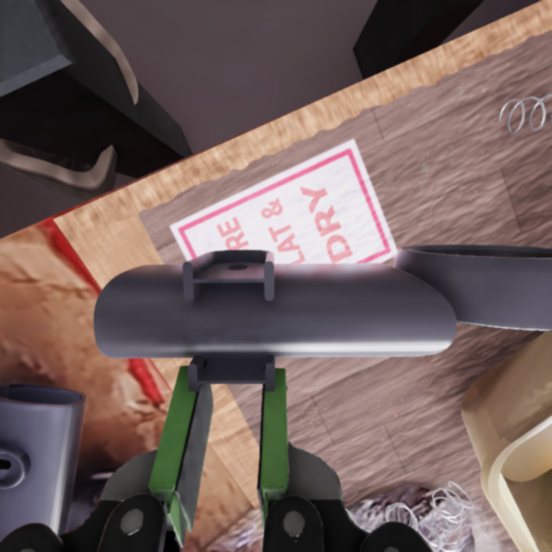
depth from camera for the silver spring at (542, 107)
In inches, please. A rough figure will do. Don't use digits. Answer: Eight inches
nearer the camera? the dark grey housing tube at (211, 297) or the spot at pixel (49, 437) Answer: The dark grey housing tube at (211, 297)
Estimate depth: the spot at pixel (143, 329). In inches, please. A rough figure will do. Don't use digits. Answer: Four inches
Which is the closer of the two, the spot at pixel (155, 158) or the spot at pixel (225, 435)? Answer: The spot at pixel (225, 435)
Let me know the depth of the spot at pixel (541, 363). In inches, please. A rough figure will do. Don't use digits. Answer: Eight inches
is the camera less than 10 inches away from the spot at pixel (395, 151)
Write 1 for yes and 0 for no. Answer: 1
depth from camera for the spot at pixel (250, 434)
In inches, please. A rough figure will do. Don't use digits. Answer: Ten inches
